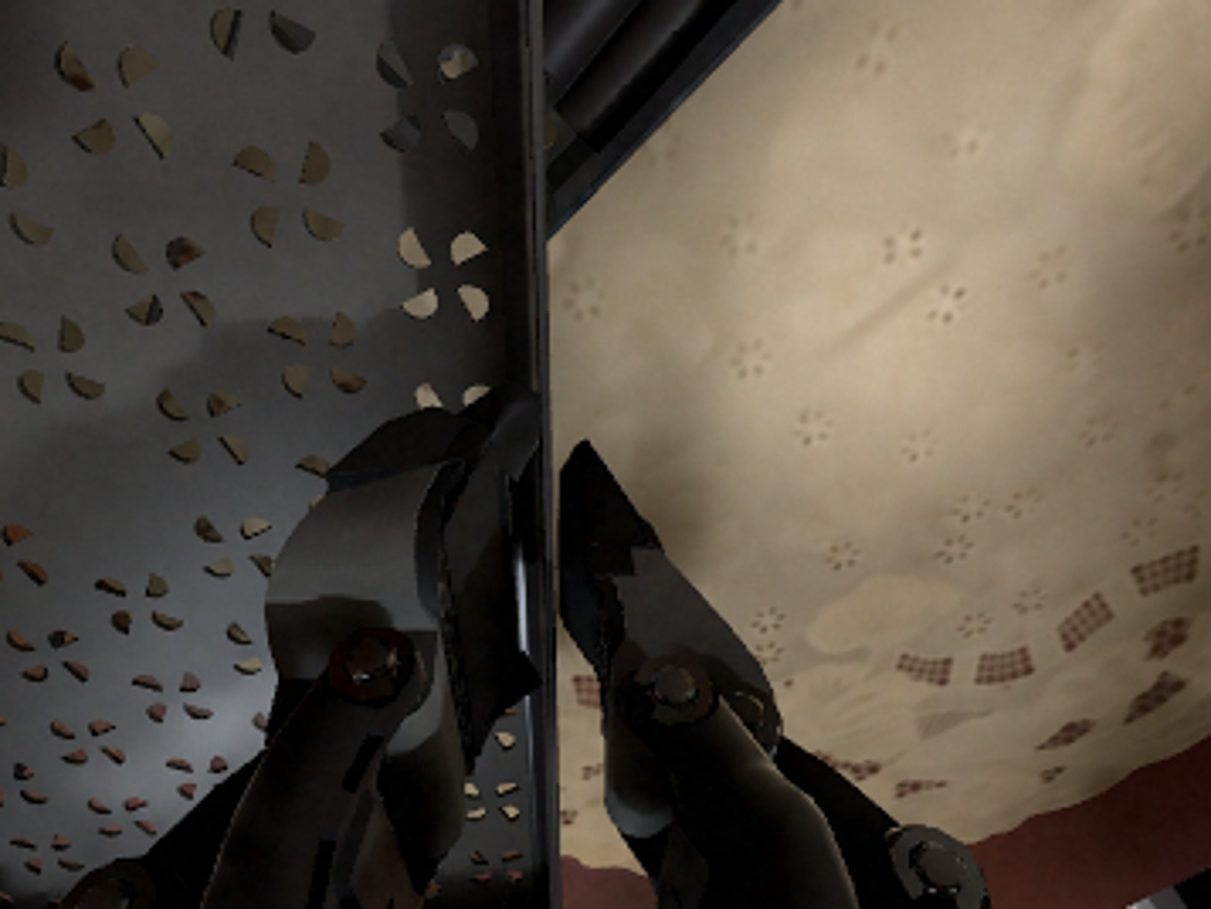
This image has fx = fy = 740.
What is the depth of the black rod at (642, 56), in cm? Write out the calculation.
Actual size ≈ 1.4 cm
Edges: (614, 31), (667, 78)
Size in pixels = √((667 - 614)² + (78 - 31)²) = 71 px
Distance = focal length · actual size / size in pixels = 740 · 1.4 / 71 = 14.6 cm
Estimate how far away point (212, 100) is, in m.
0.106
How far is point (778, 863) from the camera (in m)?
0.062
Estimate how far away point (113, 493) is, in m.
0.136
